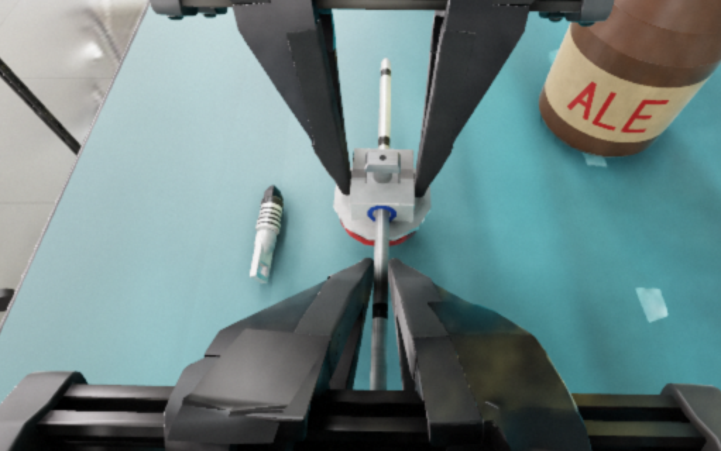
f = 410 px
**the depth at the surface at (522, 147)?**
Maybe 245 mm.

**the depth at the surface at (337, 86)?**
Maybe 172 mm.

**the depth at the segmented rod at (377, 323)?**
Maybe 150 mm.

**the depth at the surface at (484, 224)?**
Maybe 218 mm.

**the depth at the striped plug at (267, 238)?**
Maybe 206 mm.

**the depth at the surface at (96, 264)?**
Maybe 215 mm.

